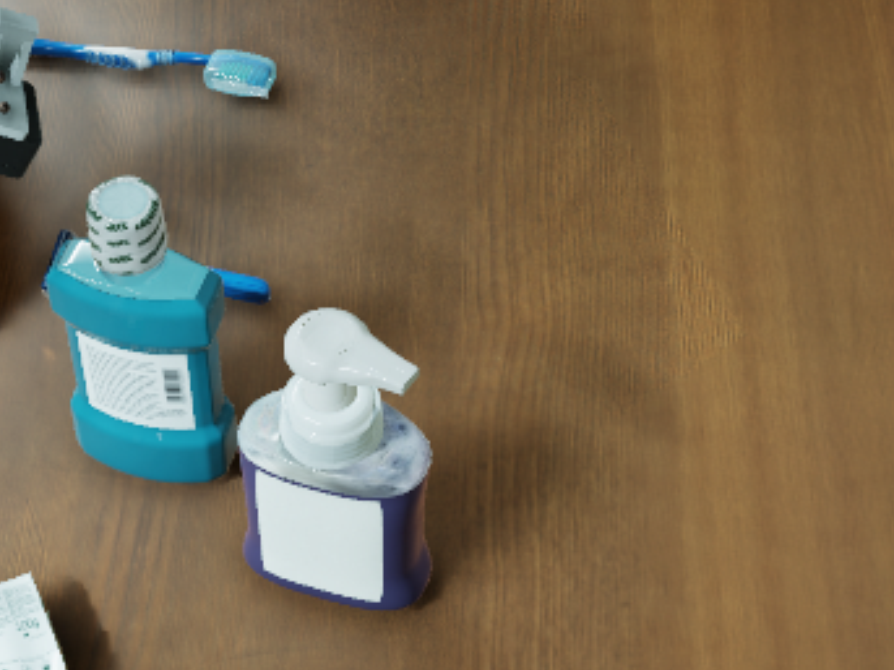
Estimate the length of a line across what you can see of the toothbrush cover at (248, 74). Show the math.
True span: about 3.8 cm
Edges: (206, 66), (273, 80)
Apparent span = sqrt((273 - 206)^2 + (80 - 66)^2) = 68 px
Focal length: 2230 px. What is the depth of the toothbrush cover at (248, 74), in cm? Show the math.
Distance from the camera = focal length * true span / apparent span = 2230 * 3.8 / 68 = 124.6 cm
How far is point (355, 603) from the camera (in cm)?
99.8
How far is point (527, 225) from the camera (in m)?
1.15
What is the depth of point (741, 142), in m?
1.18
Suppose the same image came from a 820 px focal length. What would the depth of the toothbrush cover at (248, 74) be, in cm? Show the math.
Distance from the camera = focal length * true span / apparent span = 820 * 3.8 / 68 = 45.8 cm
